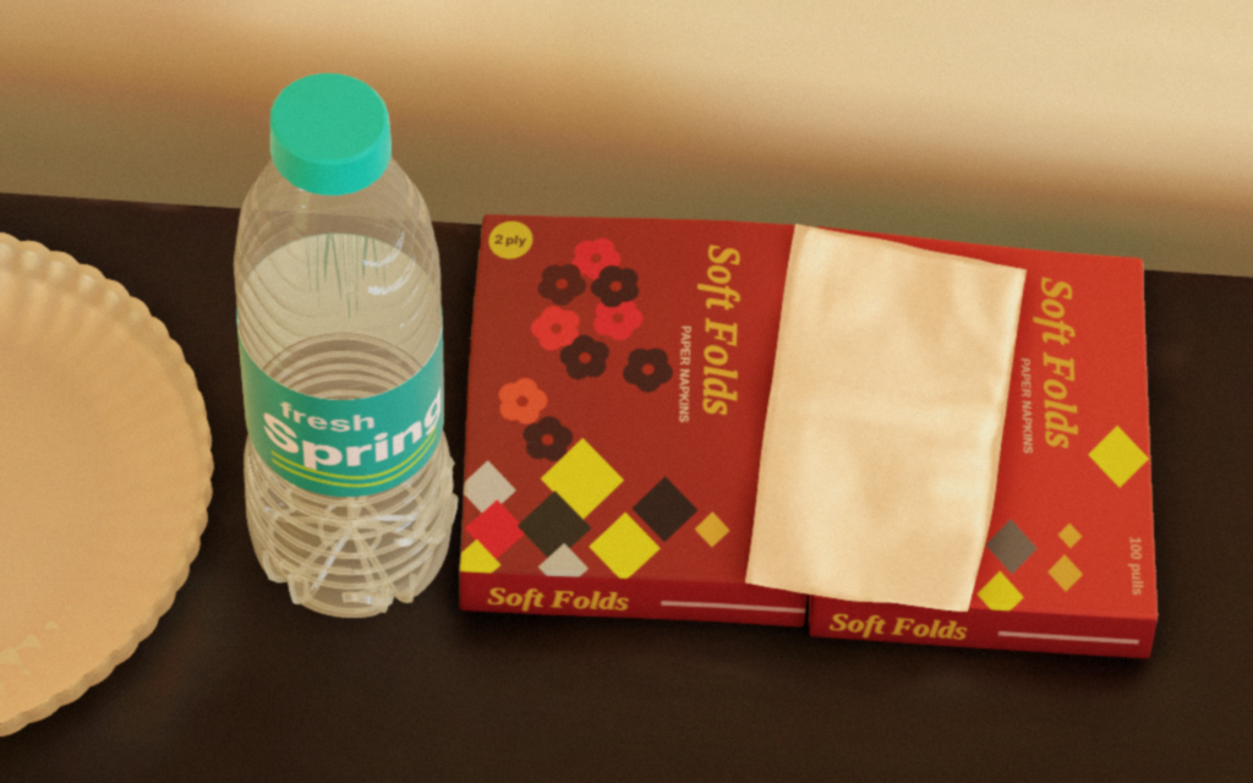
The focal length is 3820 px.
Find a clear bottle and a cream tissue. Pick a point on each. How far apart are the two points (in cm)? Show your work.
Clear bottle: pixel (302, 313), depth ~ 102.5 cm
Cream tissue: pixel (918, 332), depth ~ 119.3 cm
Offset across the image ~ 17.8 cm
Depth offset = 119.3 - 102.5 = 16.8 cm
Distance = sqrt(offset across the image**2 + depth offset**2) = sqrt(17.8**2 + 16.8**2) = 24.5 cm
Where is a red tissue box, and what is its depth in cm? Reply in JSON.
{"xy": [589, 317], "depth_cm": 119.8}
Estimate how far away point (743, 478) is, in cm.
116.6
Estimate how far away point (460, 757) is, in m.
1.131
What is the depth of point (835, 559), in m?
1.149
